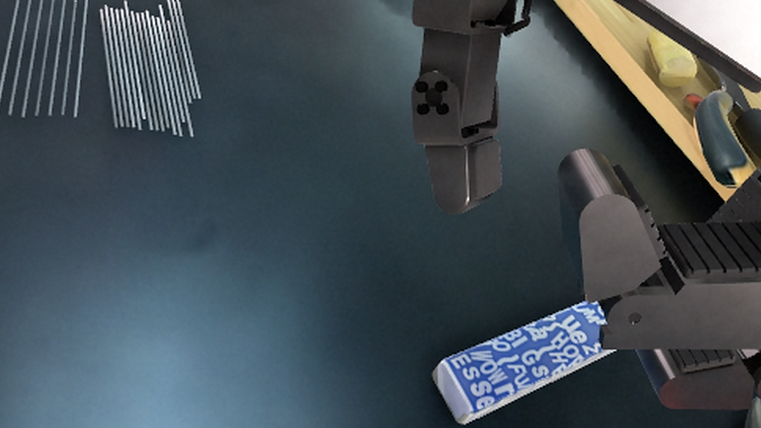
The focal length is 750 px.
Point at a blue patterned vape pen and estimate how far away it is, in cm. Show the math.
Pixel: (466, 384)
Opposite edges: (511, 331), (539, 388)
Size in the image = √((539 − 511)² + (388 − 331)²) = 64 px
Physical size ≈ 2.3 cm
Depth = focal length × physical size ÷ size in the image = 750 × 2.3 ÷ 64 = 27.0 cm
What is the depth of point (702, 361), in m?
0.216
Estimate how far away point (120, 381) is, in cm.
23.1
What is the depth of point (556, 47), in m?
0.469
